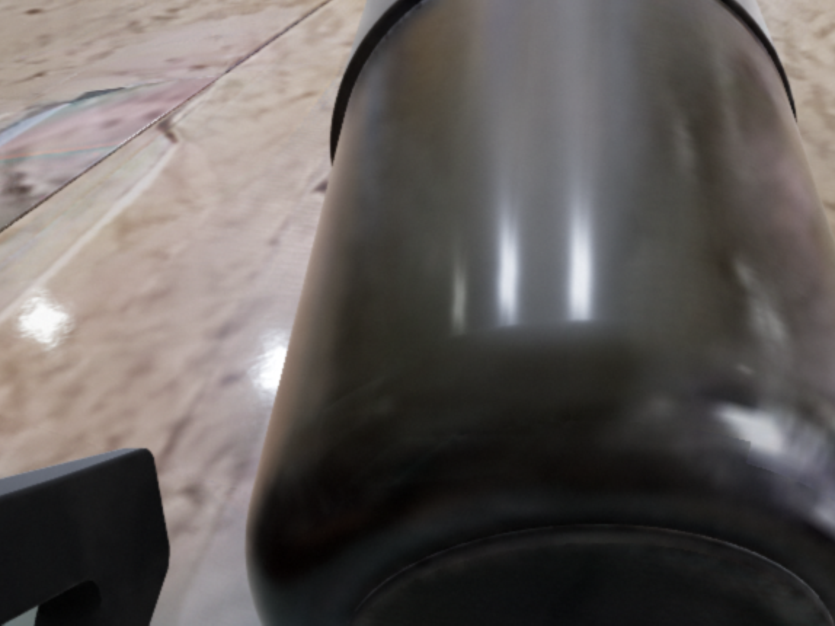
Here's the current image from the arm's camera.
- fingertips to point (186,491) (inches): 3.2
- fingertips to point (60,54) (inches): 10.0
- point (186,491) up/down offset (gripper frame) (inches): 1.1 down
